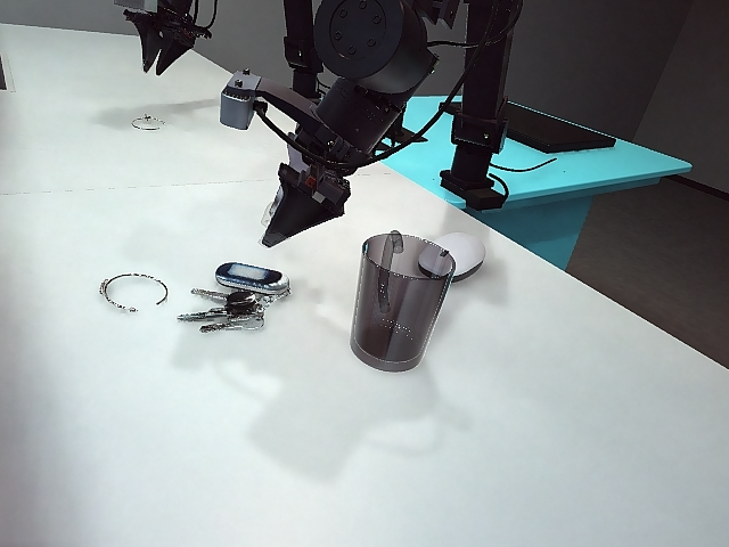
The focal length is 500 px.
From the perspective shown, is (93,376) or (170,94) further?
(170,94)

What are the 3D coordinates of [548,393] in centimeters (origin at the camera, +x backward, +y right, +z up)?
(-43.3, 15.5, -10.1)

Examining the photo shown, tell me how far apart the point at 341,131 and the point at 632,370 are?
35.0 cm

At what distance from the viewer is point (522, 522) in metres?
0.318

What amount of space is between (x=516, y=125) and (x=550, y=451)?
1.040 metres

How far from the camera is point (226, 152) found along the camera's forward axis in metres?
0.834

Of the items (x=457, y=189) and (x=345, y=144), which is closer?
(x=345, y=144)

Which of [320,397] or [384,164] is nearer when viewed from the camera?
[320,397]

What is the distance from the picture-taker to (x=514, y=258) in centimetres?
66.2

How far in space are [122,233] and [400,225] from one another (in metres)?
0.349

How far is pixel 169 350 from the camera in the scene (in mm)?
393

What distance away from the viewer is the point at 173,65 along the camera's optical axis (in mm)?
1409

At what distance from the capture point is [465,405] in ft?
1.317

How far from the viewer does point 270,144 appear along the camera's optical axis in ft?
2.999

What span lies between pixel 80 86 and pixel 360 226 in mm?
785

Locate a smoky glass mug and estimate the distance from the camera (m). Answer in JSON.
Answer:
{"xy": [401, 288], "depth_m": 0.371}

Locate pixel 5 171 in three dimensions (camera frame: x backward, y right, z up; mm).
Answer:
(-623, -458, 130)

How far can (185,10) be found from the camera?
87.0 cm

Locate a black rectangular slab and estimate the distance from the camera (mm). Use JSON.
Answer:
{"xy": [557, 140], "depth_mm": 1180}
